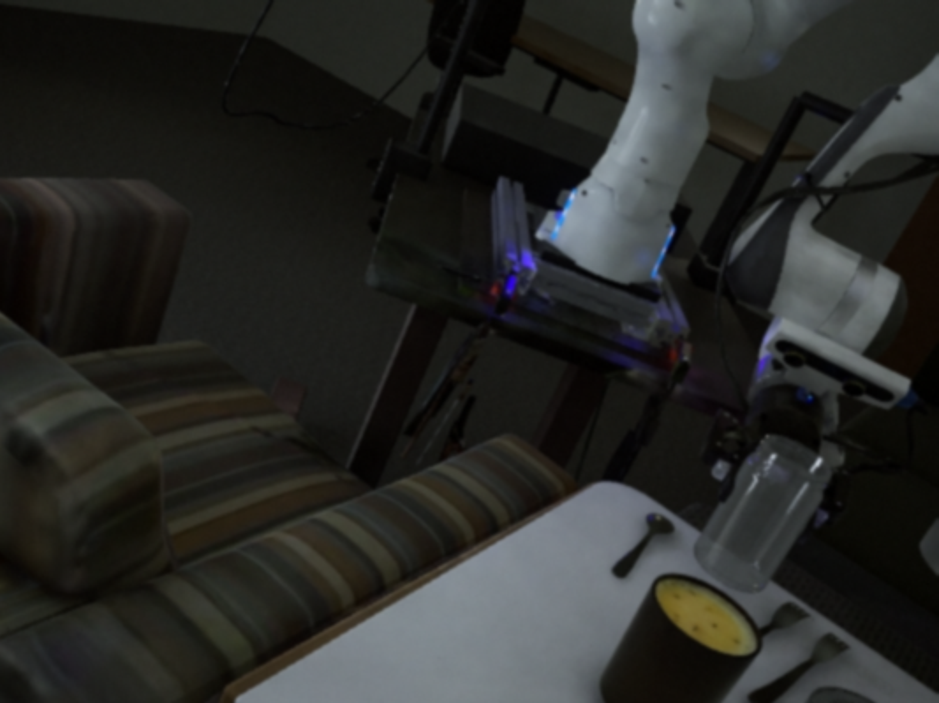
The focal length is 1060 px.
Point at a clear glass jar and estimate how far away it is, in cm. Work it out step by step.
Pixel: (767, 527)
Opposite edges: (720, 581), (804, 446)
Size in pixels = sqrt((804 - 720)^2 + (581 - 446)^2) = 159 px
True size: about 15.0 cm
Depth = focal length * true size / size in pixels = 1060 * 15.0 / 159 = 100.0 cm
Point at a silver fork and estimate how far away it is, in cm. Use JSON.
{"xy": [821, 649], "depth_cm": 98.0}
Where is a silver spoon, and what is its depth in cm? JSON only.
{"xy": [654, 522], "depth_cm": 108.4}
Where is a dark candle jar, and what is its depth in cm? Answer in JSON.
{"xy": [682, 649], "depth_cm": 76.2}
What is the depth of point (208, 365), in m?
1.572
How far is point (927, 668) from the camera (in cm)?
114.8
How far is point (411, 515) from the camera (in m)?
1.044
